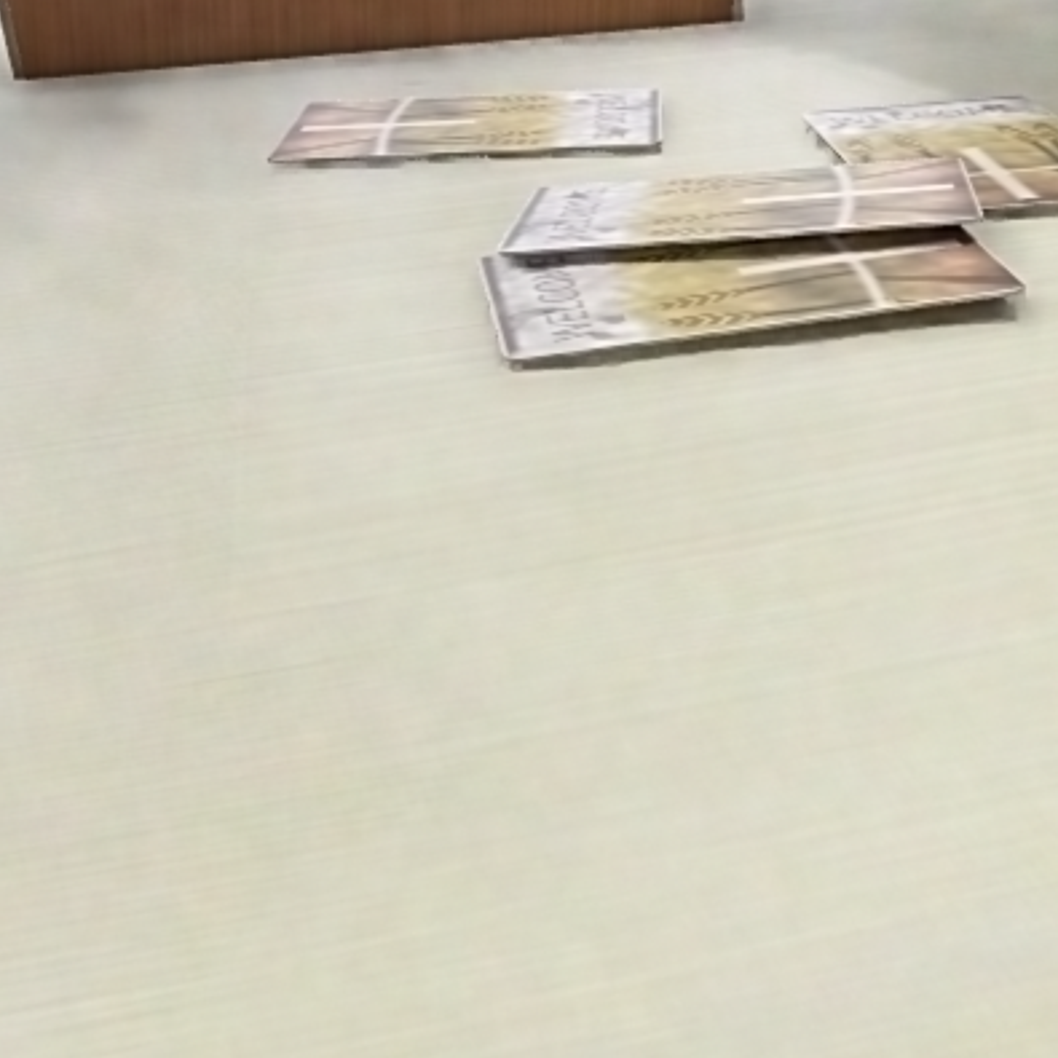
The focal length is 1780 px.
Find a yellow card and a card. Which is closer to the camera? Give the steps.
Yellow card: pixel (558, 111), depth ~ 41.5 cm
Card: pixel (1019, 167), depth ~ 36.1 cm
Compare the depths: 36.1 < 41.5
Closer to the camera: card
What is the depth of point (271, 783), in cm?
17.8
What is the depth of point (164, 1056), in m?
0.144
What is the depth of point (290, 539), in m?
0.226
